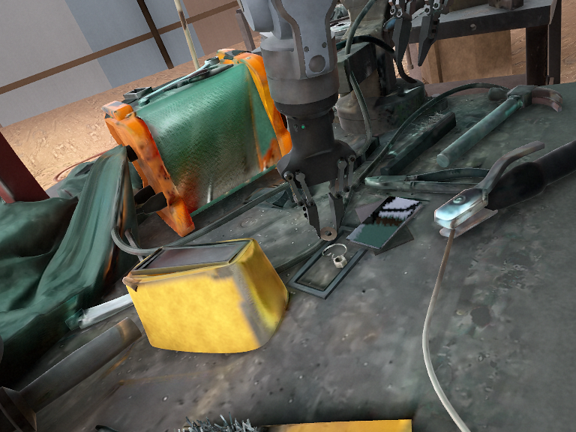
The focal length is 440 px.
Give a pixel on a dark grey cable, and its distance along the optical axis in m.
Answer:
(205, 229), 0.630 m

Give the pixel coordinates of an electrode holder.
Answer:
(455, 221)

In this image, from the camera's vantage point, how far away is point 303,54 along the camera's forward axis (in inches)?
15.30

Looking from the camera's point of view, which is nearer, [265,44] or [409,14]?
[265,44]

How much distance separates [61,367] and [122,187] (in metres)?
0.262

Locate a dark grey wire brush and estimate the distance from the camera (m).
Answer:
(396, 163), 0.659 m

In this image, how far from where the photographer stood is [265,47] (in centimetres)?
43.0

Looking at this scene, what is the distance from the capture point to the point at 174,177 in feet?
2.246

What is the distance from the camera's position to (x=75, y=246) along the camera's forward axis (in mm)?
688

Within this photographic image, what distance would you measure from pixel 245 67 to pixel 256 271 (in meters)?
0.363

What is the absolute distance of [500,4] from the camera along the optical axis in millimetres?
1214

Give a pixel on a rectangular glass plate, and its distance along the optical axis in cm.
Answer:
(386,214), 58.1 cm

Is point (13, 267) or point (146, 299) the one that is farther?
point (13, 267)

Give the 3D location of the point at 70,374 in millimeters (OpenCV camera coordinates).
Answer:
(-217, 159, 462)

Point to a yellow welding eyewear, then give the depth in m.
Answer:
(227, 292), 0.461 m

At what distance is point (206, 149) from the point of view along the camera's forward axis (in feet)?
2.294

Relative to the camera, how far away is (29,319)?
22.22 inches

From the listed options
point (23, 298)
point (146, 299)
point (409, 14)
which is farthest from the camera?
point (23, 298)

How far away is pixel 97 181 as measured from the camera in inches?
25.76

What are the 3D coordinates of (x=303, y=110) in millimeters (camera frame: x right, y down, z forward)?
(16, -107, 446)

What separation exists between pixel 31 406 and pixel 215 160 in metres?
0.404
